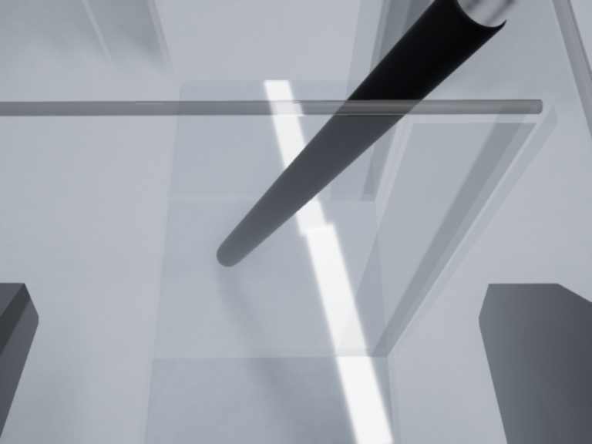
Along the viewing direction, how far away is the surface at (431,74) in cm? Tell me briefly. Depth: 6.6 cm.
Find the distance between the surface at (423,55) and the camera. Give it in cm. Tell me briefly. I'd estimate 6.4 cm.
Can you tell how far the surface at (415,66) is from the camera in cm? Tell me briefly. About 6.6 cm.
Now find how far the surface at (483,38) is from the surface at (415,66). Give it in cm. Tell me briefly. approx 0.8 cm
